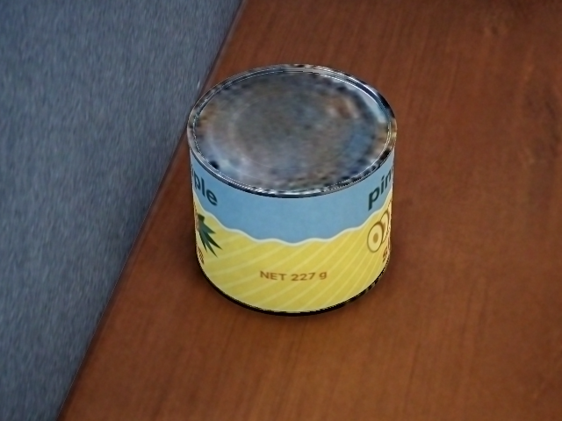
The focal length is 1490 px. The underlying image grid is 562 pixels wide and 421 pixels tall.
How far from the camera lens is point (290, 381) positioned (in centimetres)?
44.9

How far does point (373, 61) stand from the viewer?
0.57m

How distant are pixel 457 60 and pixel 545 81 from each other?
35 mm

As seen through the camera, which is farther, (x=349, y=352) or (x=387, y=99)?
(x=387, y=99)

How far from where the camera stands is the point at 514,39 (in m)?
0.58

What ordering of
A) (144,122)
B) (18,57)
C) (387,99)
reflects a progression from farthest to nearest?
(387,99), (144,122), (18,57)

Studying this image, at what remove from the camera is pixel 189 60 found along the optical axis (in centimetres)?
54.9

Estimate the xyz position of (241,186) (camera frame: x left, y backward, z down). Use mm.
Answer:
(12, -438, -7)

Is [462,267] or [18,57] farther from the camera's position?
[462,267]

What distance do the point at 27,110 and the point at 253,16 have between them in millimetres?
220

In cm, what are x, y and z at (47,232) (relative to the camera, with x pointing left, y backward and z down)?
(6.6, -41.8, 0.6)

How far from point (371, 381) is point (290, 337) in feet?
0.10

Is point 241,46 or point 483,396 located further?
point 241,46

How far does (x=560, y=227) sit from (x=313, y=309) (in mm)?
93

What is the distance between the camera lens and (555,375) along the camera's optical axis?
0.45 meters

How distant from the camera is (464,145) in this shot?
1.748 ft

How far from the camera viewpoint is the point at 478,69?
0.57 m

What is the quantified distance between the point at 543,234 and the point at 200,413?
136 mm

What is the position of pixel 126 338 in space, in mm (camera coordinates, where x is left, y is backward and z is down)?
(48, -464, 40)

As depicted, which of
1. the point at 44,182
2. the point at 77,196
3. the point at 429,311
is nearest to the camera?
the point at 44,182

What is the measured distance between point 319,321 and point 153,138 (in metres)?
0.09

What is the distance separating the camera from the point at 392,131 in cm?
45.7

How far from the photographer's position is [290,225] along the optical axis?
44.4cm
